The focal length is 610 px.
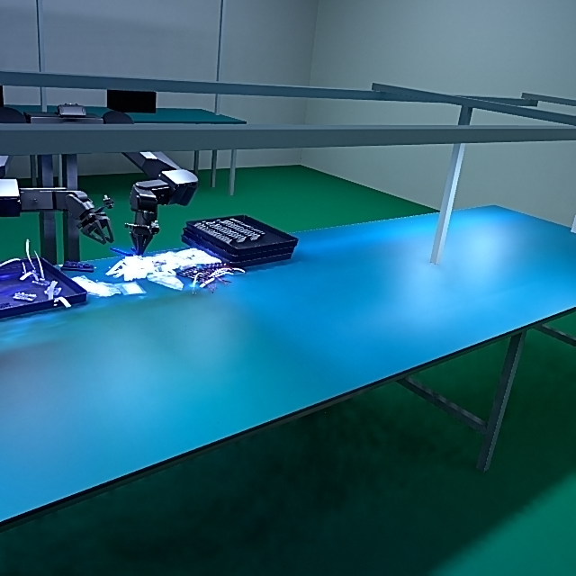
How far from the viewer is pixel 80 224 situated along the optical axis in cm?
202.8

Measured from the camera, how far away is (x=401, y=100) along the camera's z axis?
2929 mm

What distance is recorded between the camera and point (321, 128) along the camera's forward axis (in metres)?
1.37

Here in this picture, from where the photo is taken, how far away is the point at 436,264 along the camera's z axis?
107.72 inches

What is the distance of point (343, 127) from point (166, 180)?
0.97 metres

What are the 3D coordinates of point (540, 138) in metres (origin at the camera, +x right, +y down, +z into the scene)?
(0.800, -0.475, 1.947)

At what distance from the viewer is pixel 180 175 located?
2.27 m

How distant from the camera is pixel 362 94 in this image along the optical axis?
275.1 cm

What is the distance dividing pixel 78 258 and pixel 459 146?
65.42 inches

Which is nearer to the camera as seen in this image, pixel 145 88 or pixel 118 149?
pixel 118 149

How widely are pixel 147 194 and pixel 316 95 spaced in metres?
0.93

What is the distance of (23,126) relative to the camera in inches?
38.98

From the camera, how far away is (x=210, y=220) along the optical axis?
272.6 cm

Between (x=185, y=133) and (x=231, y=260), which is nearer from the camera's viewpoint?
(x=185, y=133)

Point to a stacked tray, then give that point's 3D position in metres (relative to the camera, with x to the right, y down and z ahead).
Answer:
(277, 240), at (-0.044, -0.201, 2.615)

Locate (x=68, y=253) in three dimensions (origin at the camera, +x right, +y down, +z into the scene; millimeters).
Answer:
(-915, -145, 2566)

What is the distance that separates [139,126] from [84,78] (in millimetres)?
1000

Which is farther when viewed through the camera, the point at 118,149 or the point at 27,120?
the point at 27,120
